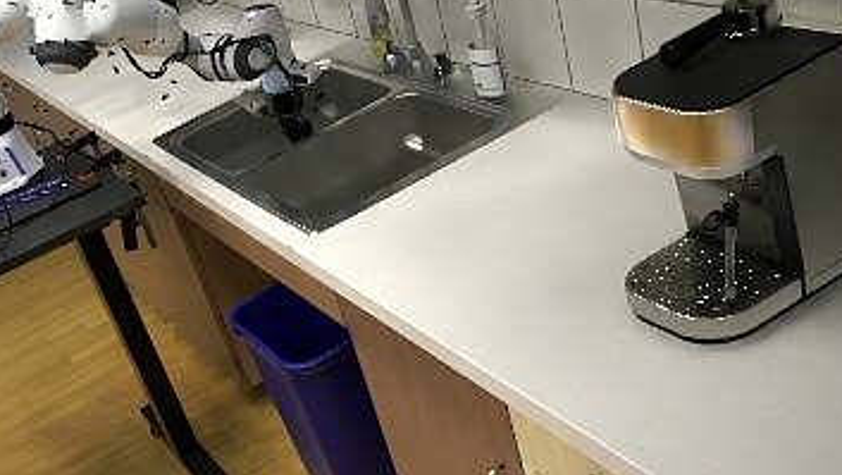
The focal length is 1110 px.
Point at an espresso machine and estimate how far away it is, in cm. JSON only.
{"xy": [790, 189], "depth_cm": 125.9}
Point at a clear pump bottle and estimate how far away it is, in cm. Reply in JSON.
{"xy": [483, 39], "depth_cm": 208.2}
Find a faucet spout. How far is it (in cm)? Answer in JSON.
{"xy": [406, 13], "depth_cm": 229.7}
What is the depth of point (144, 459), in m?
3.117
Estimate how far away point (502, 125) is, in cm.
203.8
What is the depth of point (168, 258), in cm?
306.7
